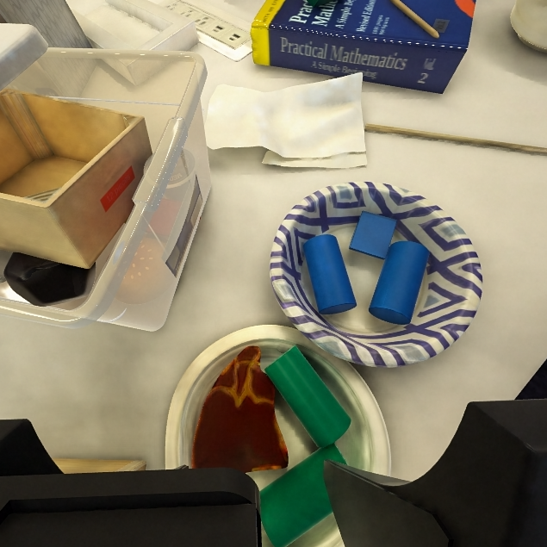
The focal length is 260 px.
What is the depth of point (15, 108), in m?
0.23
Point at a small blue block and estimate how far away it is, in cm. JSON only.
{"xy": [375, 238], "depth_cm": 21.8}
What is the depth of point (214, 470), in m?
0.03
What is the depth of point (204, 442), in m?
0.17
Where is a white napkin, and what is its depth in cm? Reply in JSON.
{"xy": [329, 135], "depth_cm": 28.2}
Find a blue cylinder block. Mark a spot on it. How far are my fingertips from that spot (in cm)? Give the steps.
Where the fingertips would meet: pixel (256, 469), depth ≈ 13.2 cm
Blue cylinder block: pixel (336, 290), depth ≈ 19.1 cm
Ahead = object depth - fingertip depth = 19.1 - 13.2 = 5.9 cm
Right of the fingertips ≈ 6.0 cm
Down from the fingertips ≈ -8.9 cm
Total distance = √(ahead² + right² + down²) = √(5.9² + 6.0² + (-8.9)²) = 12.2 cm
